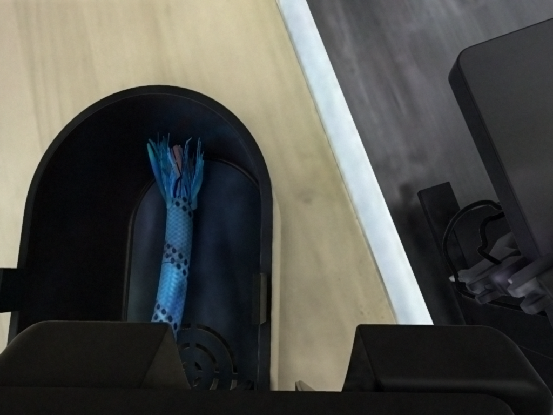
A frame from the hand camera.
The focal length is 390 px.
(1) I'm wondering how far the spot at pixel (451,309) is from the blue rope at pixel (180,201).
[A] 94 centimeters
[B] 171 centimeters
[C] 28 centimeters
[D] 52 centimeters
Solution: A
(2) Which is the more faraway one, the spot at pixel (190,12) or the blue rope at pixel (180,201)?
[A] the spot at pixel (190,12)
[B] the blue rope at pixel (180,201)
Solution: A
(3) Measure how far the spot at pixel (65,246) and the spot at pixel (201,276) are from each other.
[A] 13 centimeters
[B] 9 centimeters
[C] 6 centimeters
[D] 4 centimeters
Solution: C
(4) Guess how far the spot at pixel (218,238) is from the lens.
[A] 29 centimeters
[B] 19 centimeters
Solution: B
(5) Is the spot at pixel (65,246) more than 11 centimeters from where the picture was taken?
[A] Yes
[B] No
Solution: A
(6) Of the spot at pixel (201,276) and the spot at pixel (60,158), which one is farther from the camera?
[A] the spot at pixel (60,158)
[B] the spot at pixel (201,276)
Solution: B
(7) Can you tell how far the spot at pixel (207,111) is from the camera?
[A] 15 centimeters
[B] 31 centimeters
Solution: A
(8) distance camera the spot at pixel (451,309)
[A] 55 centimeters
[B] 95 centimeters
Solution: B
